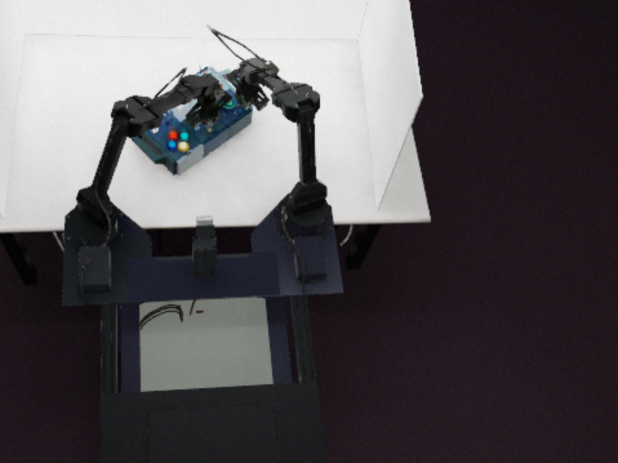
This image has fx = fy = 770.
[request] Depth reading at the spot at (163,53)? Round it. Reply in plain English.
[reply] The picture puts the spot at (163,53) at a depth of 2.5 m.
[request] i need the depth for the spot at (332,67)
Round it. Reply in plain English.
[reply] Measured from the camera, the spot at (332,67) is 2.6 m away.
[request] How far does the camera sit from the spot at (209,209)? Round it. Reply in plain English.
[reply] The distance from the camera to the spot at (209,209) is 2.3 m.
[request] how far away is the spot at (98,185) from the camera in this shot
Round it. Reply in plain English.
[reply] From where the picture was taken, the spot at (98,185) is about 1.9 m away.
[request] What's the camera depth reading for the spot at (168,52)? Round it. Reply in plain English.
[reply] The spot at (168,52) sits 2.5 m from the camera.
